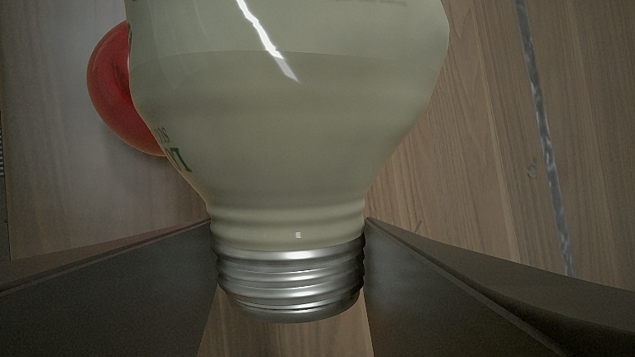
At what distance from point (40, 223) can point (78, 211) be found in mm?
19

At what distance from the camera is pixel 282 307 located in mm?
75

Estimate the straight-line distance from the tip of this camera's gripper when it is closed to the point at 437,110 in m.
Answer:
0.287

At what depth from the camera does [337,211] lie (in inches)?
2.93

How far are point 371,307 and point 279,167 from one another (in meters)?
0.038

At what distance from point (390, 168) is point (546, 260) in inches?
8.30

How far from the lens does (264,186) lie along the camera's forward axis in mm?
66

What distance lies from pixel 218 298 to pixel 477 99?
0.303 meters

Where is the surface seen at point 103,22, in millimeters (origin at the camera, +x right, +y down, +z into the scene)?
(-137, -100, 235)

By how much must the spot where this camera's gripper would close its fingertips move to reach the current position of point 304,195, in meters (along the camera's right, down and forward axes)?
(0.005, -0.010, -0.027)

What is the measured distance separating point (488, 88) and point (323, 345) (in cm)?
29.4

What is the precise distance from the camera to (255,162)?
0.205 feet

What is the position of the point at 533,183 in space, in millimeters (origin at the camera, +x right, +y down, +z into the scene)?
(229, 6, 387)

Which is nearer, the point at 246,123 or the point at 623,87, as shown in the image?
the point at 246,123

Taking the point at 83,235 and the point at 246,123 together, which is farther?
the point at 83,235

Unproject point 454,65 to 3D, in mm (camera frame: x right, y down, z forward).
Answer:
(134, -111, 359)

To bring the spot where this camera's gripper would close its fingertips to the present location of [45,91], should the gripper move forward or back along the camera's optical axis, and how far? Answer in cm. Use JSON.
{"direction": "forward", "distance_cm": 12.3}

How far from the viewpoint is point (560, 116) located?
16.49 inches

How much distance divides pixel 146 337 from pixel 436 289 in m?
0.044

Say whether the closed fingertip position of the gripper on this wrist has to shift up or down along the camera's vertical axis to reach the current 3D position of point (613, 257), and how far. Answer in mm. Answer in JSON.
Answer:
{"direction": "down", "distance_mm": 79}

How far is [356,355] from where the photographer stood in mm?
281

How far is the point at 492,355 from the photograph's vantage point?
28 mm

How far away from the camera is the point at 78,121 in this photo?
0.732ft

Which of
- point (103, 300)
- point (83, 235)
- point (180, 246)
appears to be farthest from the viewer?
point (83, 235)

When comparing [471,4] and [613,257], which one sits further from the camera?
[613,257]

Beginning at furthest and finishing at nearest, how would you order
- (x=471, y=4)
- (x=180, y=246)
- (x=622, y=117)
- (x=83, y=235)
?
1. (x=622, y=117)
2. (x=471, y=4)
3. (x=83, y=235)
4. (x=180, y=246)

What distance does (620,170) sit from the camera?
0.457m
